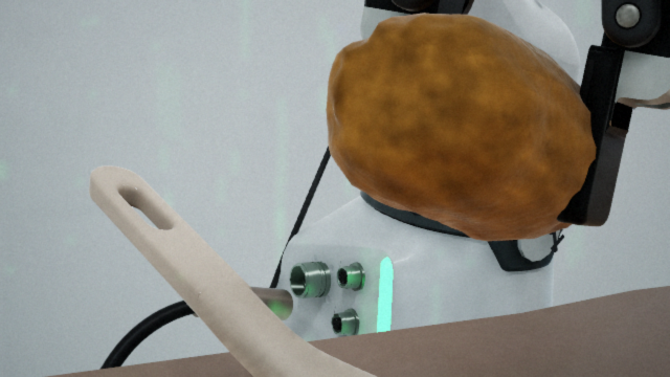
<question>The brush at 264,337 nearer to the lens than pixel 415,180? True or false?</question>
<answer>false</answer>
<question>Check: pixel 498,134 nearer than 12 centimetres to camera? True or false?</question>
<answer>false</answer>
<question>quick q: pixel 594,114 under 62 centimetres from the cam? True or false?</question>
<answer>true</answer>
<question>How far back from the lens is pixel 475,168 (cm)? Reply in plain English.</question>
<answer>Depth: 28.7 centimetres.</answer>
<question>Pixel 640,103 is how far from the camera (cm)? Reply in plain English.</question>
<answer>31.7 centimetres or so.</answer>
<question>Compared with pixel 619,84, is pixel 421,315 closer to the camera? True or false?</question>
<answer>false</answer>
